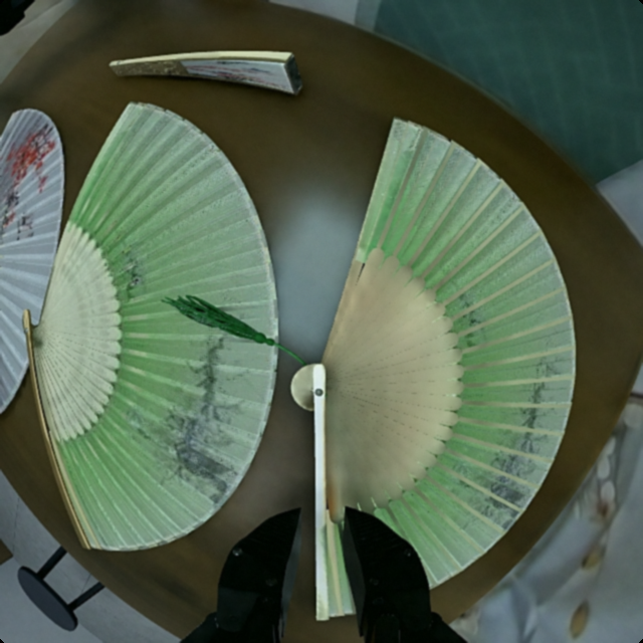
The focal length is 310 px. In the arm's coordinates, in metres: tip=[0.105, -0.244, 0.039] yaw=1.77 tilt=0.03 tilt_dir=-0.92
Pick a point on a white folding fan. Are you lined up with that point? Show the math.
White folding fan: at (217, 67)
Spot straight below the gripper: (323, 498)
Gap right in the image ≈ -0.081 m
Gap up in the image ≈ 0.303 m
Image right, in the arm's axes = (cos(yaw), sin(yaw)) = (cos(1.77), sin(1.77)) = (-0.198, 0.980)
Image up, in the arm's axes = (-sin(yaw), cos(yaw)) = (-0.980, -0.198)
Move = gap right * image right + gap up * image up = -0.081 * (-0.198, 0.980) + 0.303 * (-0.980, -0.198) = (-0.281, -0.139) m
New position = tip + move = (0.105, -0.244) + (-0.281, -0.139) = (-0.176, -0.383) m
Distance to move = sqrt((-0.281)^2 + (-0.139)^2) = 0.313 m
Lined up (within 0.02 m)? 0.313 >= 0.02, so no
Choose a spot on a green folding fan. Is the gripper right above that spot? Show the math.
Green folding fan: at (385, 382)
Spot straight below the gripper: (323, 498)
Gap right in the image ≈ 0.036 m
Gap up in the image ≈ 0.070 m
Image right, in the arm's axes = (cos(yaw), sin(yaw)) = (cos(1.77), sin(1.77)) = (-0.198, 0.980)
Image up, in the arm's axes = (-sin(yaw), cos(yaw)) = (-0.980, -0.198)
Move = gap right * image right + gap up * image up = 0.036 * (-0.198, 0.980) + 0.070 * (-0.980, -0.198) = (-0.076, 0.021) m
New position = tip + move = (0.105, -0.244) + (-0.076, 0.021) = (0.029, -0.223) m
Distance to move = sqrt((-0.076)^2 + 0.021^2) = 0.079 m
Lined up (within 0.02 m)? 0.079 >= 0.02, so no
